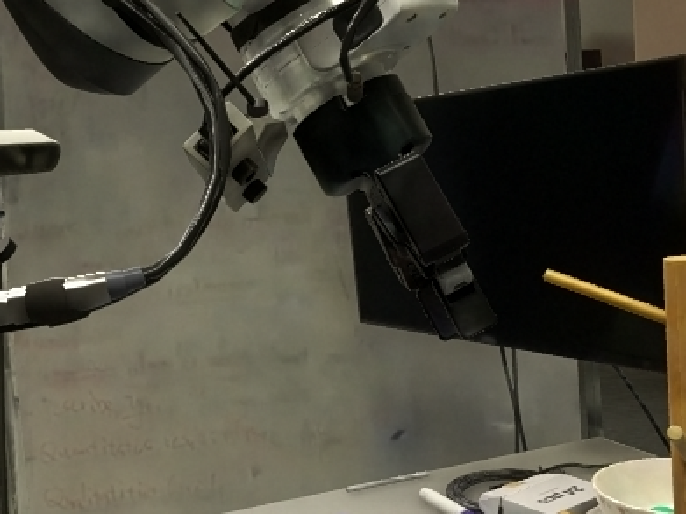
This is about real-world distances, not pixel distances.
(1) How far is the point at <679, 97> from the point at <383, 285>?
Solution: 62 cm
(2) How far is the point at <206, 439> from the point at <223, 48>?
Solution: 76 cm
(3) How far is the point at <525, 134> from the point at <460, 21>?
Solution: 78 cm
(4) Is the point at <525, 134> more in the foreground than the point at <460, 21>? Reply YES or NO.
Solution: YES
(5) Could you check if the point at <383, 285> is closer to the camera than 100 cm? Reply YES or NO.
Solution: NO
